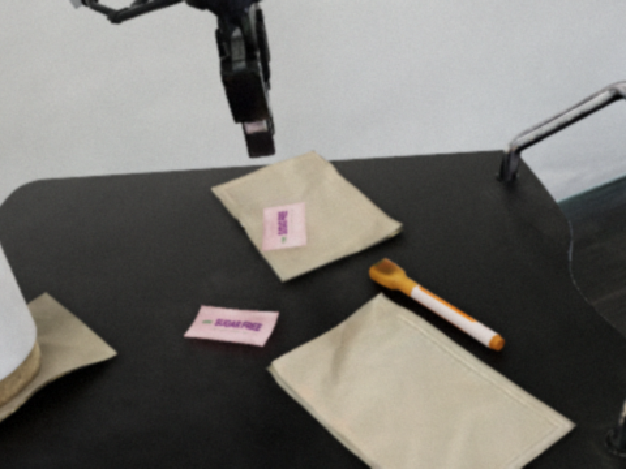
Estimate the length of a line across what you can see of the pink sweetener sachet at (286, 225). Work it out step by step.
Real size ≈ 3.5 cm
Edge pixels: (263, 227), (304, 225)
Apparent size = √((304 - 263)² + (227 - 225)²) = 41 px
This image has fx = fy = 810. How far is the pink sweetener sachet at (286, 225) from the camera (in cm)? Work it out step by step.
Distance = focal length × real size / apparent size = 810 × 3.5 / 41 = 69.1 cm
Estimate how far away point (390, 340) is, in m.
0.55
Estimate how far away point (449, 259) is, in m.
0.61
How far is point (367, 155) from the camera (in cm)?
178.7
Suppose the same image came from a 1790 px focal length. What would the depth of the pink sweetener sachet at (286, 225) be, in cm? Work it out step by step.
Distance = focal length × real size / apparent size = 1790 × 3.5 / 41 = 152.8 cm
